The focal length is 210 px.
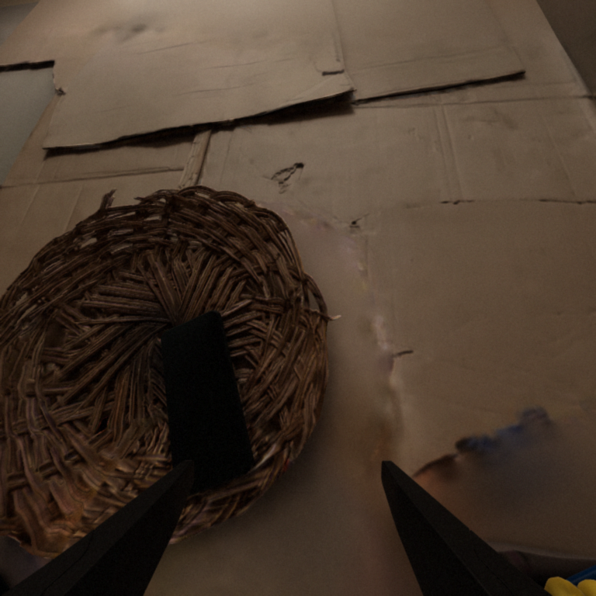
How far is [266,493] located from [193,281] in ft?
0.845

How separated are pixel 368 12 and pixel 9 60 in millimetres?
951

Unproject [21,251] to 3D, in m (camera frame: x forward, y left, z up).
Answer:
(0.349, 0.470, 0.078)

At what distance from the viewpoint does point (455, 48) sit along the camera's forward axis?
39.8 centimetres

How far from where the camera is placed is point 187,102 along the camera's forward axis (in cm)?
41.5

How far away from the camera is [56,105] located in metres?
0.460

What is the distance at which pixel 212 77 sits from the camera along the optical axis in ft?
1.428

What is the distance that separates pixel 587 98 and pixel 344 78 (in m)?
0.398

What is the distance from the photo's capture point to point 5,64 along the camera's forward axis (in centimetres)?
55.3

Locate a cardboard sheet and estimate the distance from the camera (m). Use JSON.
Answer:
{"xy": [220, 42], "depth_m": 0.478}

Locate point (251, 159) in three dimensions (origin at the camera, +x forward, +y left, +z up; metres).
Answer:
(0.365, 0.082, 0.246)

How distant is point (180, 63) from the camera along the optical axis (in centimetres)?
46.5

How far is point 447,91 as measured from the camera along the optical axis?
0.372 metres

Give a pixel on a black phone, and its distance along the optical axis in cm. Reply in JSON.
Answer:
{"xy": [220, 457], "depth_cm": 19.6}

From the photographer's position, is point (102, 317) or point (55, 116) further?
point (55, 116)

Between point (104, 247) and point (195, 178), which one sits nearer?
point (104, 247)

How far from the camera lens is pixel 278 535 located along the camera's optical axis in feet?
0.664

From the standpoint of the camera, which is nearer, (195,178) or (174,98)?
(195,178)

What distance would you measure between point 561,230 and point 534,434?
261 millimetres
